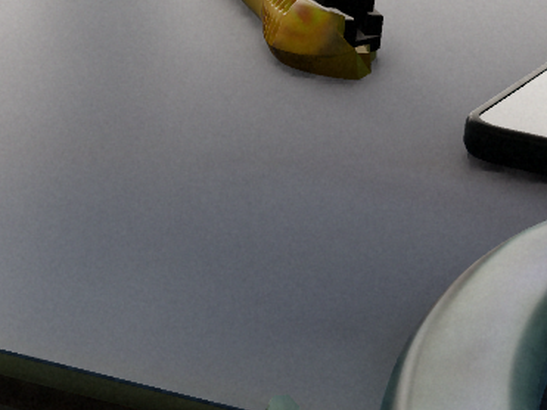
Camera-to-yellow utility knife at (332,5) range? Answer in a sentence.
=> In this image, the depth of the yellow utility knife at (332,5) is roughly 41.3 centimetres.
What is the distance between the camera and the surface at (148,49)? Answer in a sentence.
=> The distance between the lens and the surface at (148,49) is 41.1 centimetres.
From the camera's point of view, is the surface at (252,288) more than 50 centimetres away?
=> No.
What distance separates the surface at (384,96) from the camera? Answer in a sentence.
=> The camera sees the surface at (384,96) at a depth of 38.7 centimetres.
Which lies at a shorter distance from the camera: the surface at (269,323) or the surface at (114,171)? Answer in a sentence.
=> In the depth comparison of the surface at (269,323) and the surface at (114,171), the closer one is the surface at (269,323).
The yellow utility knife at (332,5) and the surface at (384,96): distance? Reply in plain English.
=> Straight-line distance, the yellow utility knife at (332,5) to the surface at (384,96): 4.1 centimetres.
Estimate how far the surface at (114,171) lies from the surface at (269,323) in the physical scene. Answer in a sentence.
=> A straight line from the surface at (269,323) to the surface at (114,171) would be 8.2 centimetres long.
